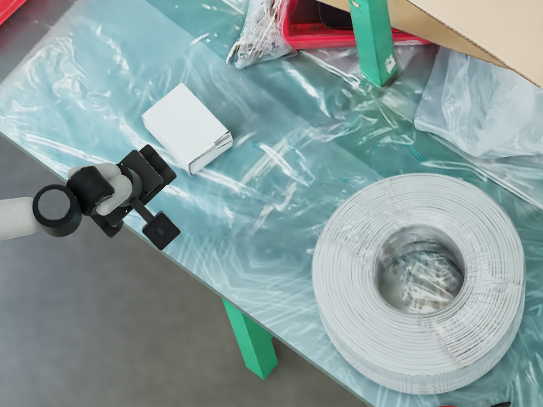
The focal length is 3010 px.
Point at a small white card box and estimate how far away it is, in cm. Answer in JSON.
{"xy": [187, 146], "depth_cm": 461.4}
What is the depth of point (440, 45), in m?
4.55
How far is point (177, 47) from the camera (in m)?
4.73
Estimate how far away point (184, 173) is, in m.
4.66
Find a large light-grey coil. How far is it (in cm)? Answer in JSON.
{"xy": [443, 352], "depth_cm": 439.9}
